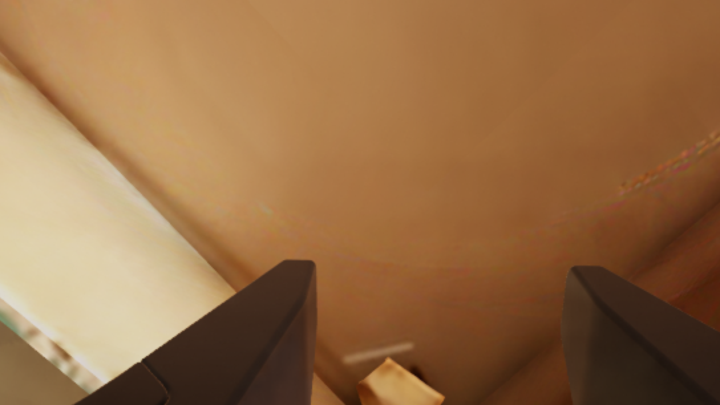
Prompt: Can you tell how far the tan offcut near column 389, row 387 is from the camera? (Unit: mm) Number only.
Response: 214

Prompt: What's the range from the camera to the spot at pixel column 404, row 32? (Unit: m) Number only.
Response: 0.200

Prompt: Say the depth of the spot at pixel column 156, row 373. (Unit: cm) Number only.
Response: 7.4

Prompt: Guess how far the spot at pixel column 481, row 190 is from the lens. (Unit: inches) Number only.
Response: 8.1

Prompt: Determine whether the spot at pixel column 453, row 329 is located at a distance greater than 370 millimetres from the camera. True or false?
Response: False

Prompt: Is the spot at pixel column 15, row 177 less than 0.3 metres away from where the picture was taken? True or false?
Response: True

